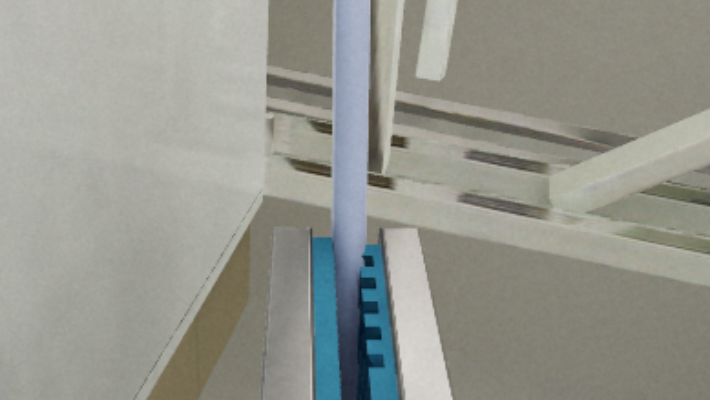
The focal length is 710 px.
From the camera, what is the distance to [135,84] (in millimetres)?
234

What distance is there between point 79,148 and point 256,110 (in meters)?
0.18

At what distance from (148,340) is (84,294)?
0.07 meters

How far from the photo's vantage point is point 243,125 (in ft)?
1.19

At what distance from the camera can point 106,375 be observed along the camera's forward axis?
262 millimetres

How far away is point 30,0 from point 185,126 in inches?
4.71

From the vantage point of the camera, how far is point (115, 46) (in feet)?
0.70

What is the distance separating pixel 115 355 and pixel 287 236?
0.19 metres

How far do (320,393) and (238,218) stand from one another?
12.00 inches

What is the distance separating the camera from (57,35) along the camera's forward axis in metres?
0.18

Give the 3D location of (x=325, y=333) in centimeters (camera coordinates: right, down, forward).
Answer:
(-0.4, 1.7, 9.4)

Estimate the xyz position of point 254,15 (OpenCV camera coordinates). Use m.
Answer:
(-0.050, -0.091, 0.342)

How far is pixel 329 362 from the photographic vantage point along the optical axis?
9.1 centimetres

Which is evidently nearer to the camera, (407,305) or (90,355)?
(407,305)

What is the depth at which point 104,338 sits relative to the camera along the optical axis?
254 millimetres

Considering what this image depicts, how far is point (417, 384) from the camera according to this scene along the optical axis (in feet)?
0.29

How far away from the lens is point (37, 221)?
194mm

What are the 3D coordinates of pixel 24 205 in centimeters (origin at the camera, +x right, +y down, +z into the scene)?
(-8.9, 0.2, 18.6)

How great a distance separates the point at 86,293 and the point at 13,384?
3.9 centimetres
